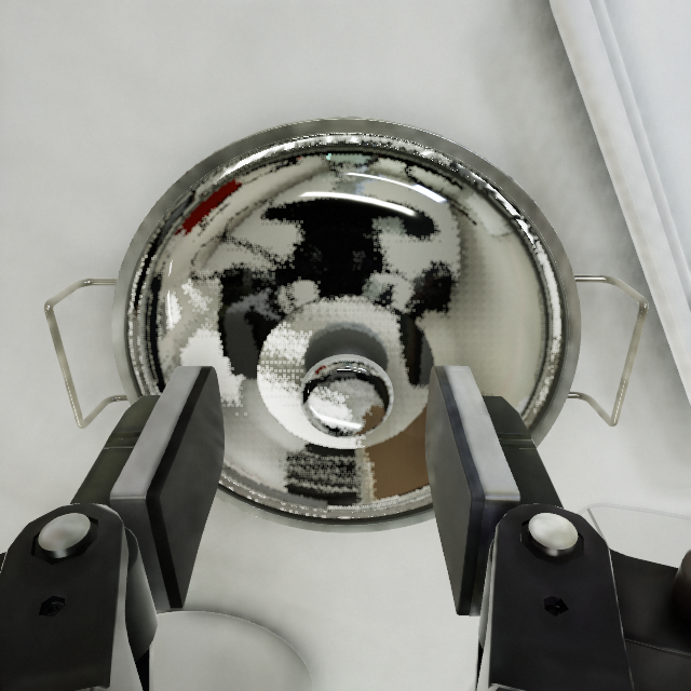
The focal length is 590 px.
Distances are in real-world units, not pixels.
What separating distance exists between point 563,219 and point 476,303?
0.168 ft

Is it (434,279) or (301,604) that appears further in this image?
(301,604)

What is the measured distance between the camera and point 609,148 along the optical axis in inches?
4.82

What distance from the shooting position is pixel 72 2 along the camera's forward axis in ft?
0.42

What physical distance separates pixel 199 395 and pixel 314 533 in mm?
122

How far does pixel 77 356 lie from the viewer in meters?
0.17

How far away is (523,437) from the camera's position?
91mm

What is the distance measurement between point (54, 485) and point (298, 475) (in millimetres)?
105

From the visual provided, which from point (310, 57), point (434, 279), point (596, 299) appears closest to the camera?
point (434, 279)

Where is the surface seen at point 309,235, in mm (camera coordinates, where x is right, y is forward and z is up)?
(-7, 109, 20)

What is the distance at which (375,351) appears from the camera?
118 mm

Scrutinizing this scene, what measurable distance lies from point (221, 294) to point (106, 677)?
0.07 m

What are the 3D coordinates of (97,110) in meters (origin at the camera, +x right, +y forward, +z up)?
(-0.059, 0.139, 0.056)

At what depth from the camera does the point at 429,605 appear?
0.717ft

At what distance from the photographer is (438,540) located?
203 millimetres

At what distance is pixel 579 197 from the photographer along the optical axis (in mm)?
147

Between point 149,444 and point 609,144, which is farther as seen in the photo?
point 609,144
